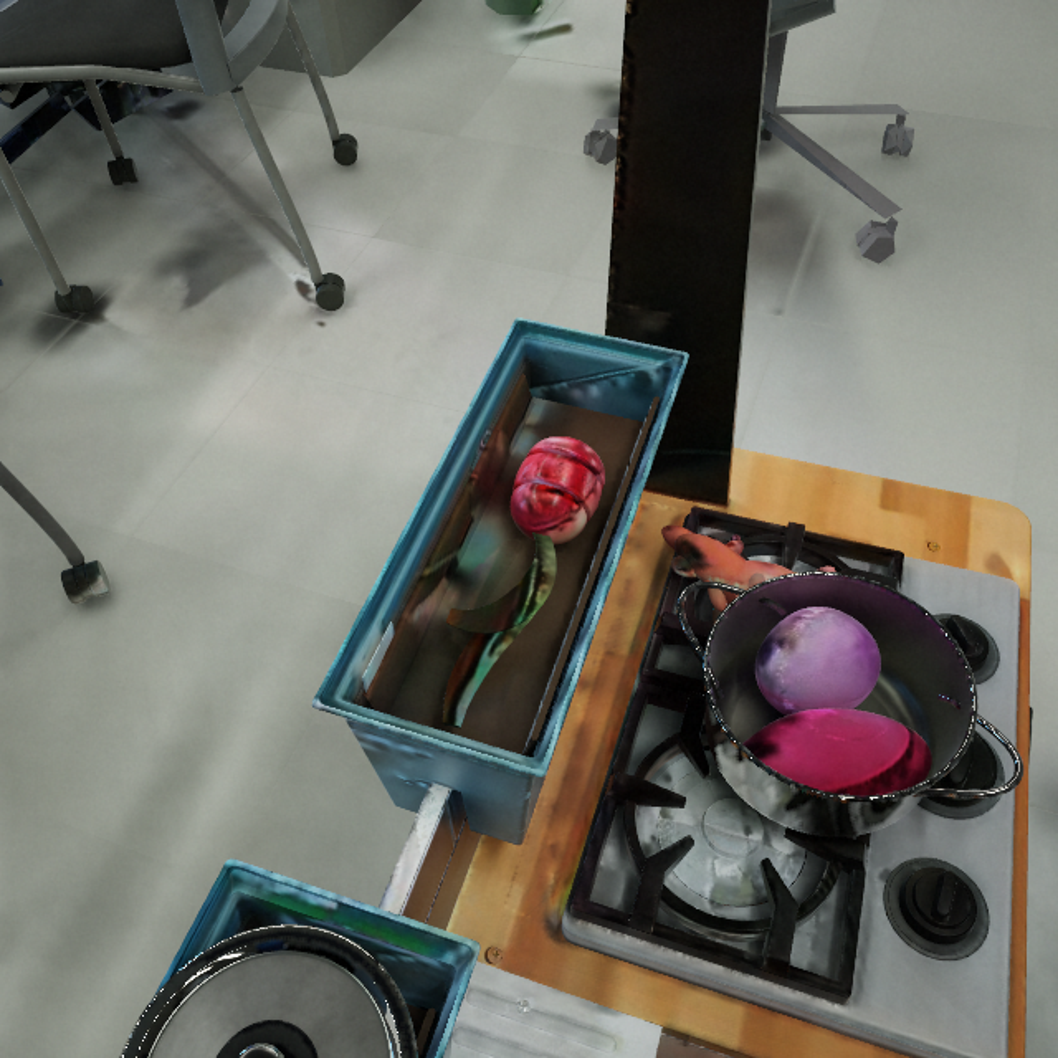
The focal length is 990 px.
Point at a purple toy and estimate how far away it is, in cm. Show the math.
Position in the image: (830, 640)
Endpoints: (755, 665), (879, 653)
Size in pixels = sqrt((879 - 755)^2 + (665 - 653)^2) = 125 px
True size: about 6.3 cm
Distance from the camera = focal length * true size / size in pixels = 990 * 6.3 / 125 = 49.9 cm
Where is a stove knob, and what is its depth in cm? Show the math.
Position in the image: (939, 896)
Endpoints: (913, 930), (963, 880)
Size in pixels = sqrt((963 - 913)^2 + (930 - 880)^2) = 71 px
True size: about 3.6 cm
Distance from the camera = focal length * true size / size in pixels = 990 * 3.6 / 71 = 50.2 cm
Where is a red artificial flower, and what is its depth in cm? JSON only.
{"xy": [566, 478], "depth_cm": 49.0}
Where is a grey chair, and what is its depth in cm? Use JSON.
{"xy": [73, 579], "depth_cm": 134.6}
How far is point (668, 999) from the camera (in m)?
0.49
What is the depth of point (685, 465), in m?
0.67
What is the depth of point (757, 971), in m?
0.47
